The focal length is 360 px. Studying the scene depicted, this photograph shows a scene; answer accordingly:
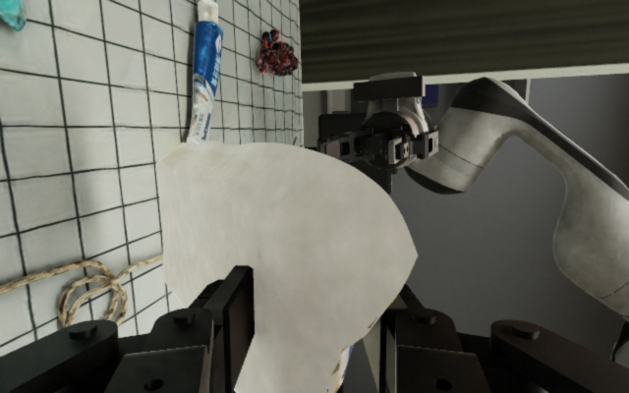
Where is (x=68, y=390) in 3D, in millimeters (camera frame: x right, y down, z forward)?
(-46, 36, 67)

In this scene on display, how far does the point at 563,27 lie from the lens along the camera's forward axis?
91.2cm

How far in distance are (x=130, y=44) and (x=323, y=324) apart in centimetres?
37.1

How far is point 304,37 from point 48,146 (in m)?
0.935

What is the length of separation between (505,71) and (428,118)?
64.1cm

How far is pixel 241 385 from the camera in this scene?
0.131 m

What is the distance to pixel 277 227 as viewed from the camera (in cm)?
9.8

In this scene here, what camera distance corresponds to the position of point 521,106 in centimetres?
48.2

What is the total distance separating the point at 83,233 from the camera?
1.030ft

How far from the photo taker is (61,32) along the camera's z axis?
290 mm

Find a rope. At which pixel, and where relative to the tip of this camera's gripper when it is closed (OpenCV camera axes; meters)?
[63, 313], offset (-0.203, 0.062, 0.174)

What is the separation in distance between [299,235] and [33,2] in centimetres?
31.4

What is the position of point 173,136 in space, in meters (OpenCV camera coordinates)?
(-0.167, -0.071, 0.421)

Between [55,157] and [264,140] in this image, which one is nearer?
[55,157]

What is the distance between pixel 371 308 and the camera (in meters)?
0.080

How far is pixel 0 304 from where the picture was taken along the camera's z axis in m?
0.255

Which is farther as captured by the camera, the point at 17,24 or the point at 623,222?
the point at 623,222

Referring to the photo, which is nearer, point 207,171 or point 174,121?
point 207,171
